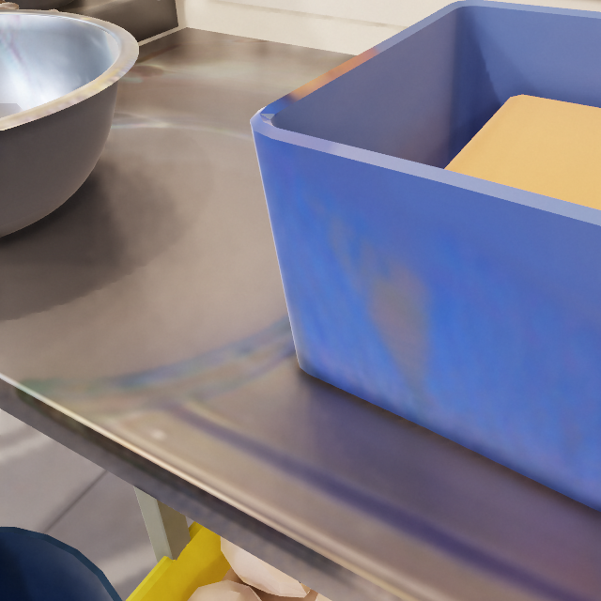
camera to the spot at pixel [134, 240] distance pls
435 millimeters.
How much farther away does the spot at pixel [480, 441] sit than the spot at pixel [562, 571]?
38 millimeters.
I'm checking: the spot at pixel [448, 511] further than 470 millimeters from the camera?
No.
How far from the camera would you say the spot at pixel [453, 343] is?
252 millimeters.
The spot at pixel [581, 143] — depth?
335 millimeters.
